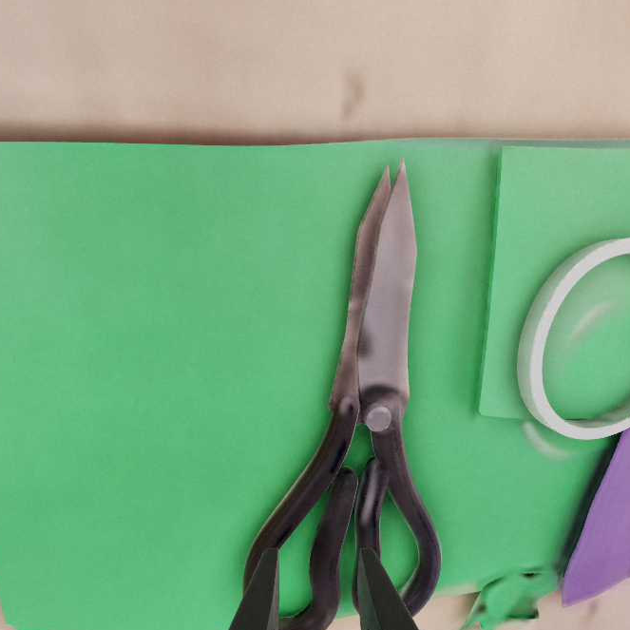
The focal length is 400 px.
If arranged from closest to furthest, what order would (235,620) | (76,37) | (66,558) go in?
(235,620) < (76,37) < (66,558)

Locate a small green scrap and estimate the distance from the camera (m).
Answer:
(534, 586), 0.208 m

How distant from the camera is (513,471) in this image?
18.5 centimetres

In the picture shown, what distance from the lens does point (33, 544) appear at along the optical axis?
5.36 inches

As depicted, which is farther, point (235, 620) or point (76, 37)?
point (76, 37)

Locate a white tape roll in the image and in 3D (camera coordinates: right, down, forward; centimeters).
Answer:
[544,296], at (8.8, -0.7, 15.4)

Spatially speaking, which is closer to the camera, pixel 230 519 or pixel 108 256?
pixel 108 256

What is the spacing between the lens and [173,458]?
0.463 ft

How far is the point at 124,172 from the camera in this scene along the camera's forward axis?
115mm

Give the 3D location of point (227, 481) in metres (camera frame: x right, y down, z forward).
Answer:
(-0.033, 0.063, 0.149)

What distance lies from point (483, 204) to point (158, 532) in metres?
0.172

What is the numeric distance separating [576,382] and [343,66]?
0.160 metres

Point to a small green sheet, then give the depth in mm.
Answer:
(561, 210), 152 mm

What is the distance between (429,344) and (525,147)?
7.8cm

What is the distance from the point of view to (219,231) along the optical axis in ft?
0.412

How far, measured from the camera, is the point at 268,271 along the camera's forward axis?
13.3 cm

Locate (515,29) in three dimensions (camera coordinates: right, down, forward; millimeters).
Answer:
(70, -99, 140)

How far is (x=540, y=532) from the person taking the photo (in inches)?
7.88

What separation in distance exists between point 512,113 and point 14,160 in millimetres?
163

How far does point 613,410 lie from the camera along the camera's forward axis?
185 millimetres

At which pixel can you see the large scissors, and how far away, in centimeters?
(381,247), 13.3 centimeters
